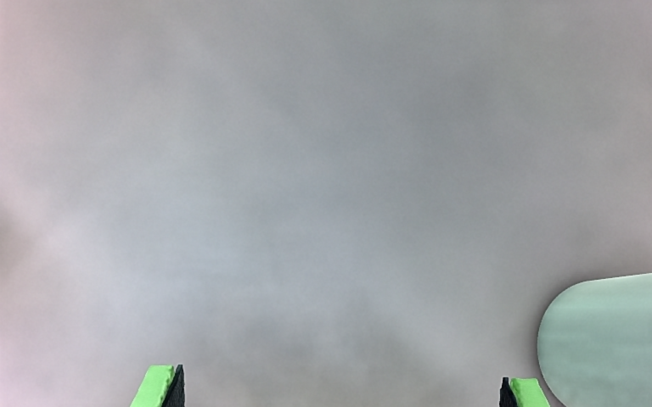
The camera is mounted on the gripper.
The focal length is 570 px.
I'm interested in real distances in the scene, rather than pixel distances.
The direct distance between the spot at pixel <222, 22> and the spot at pixel <467, 208> works out to 150 millimetres.
From the viewpoint of this photo, the spot at pixel <540, 265> is 283 millimetres away.
In this image, the depth of the spot at pixel <335, 219> is roughly 270 millimetres.
The range from the camera to the spot at pixel <536, 114> is 294 millimetres.
Comparing the spot at pixel <467, 371> with the spot at pixel <610, 331>, the nearer to the camera is the spot at pixel <610, 331>.
The spot at pixel <222, 22> sits 275 millimetres from the camera.
From the spot at pixel <536, 114> to the spot at pixel <540, 265> it is 78 millimetres.
